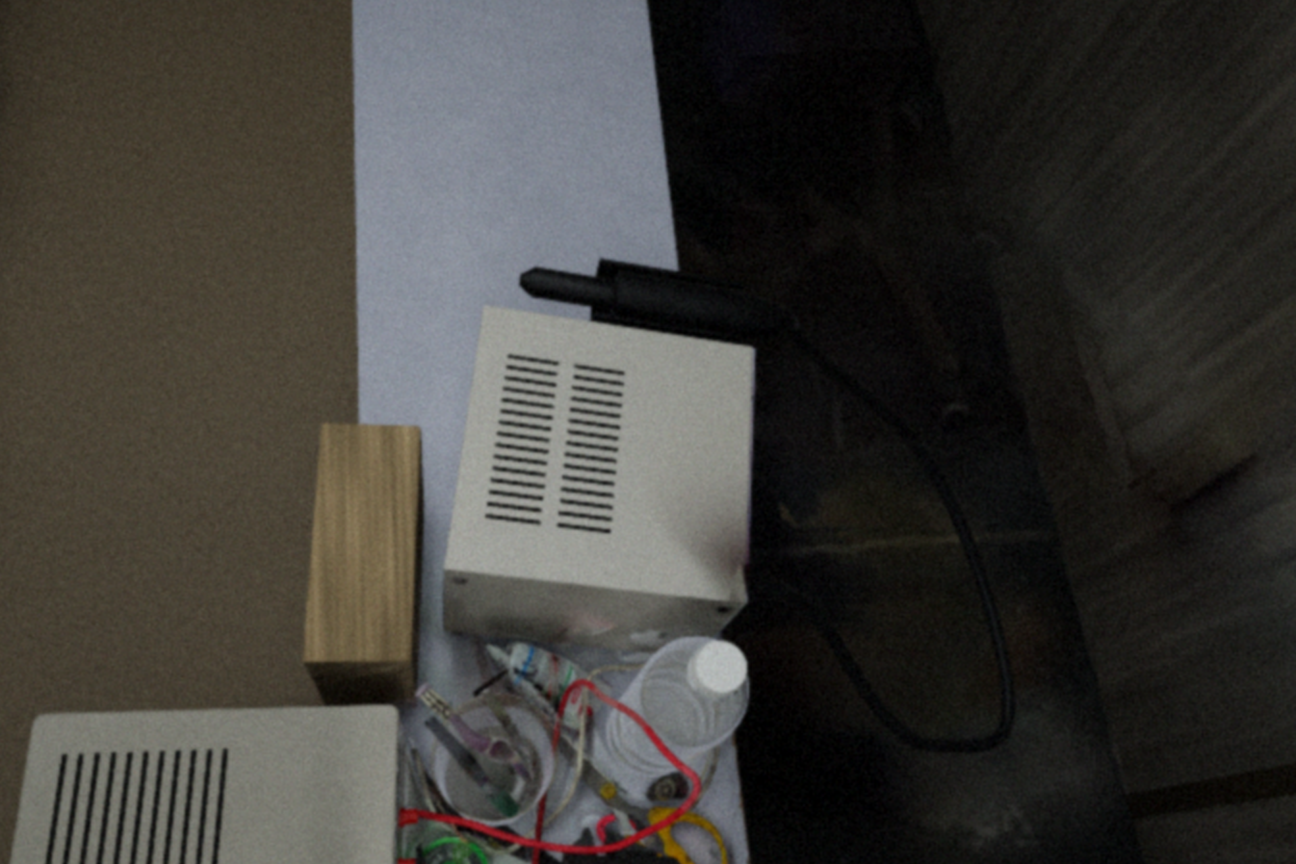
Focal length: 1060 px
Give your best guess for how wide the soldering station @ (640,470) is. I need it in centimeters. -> 18.8 centimetres
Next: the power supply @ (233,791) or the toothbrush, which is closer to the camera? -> the power supply
